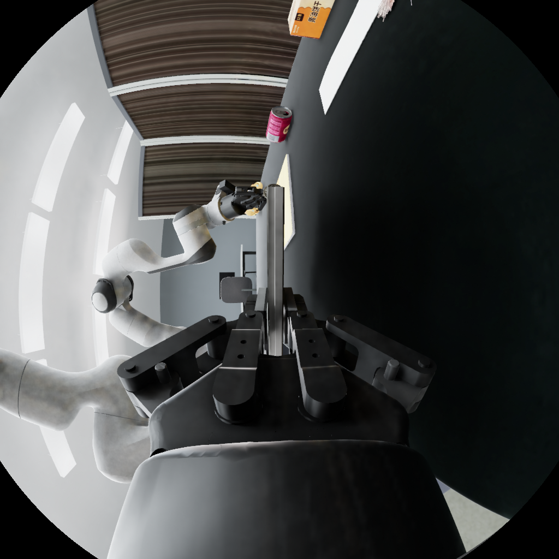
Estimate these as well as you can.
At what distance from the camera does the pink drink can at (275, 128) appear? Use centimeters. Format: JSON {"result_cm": 45.8}
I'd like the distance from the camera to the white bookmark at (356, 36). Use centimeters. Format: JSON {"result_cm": 14.3}
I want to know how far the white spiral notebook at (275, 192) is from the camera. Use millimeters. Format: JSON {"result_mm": 108}
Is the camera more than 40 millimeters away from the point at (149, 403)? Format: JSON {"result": true}
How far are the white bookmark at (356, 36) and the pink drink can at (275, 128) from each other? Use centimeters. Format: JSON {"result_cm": 33.9}
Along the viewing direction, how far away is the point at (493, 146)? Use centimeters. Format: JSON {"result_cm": 6.3}
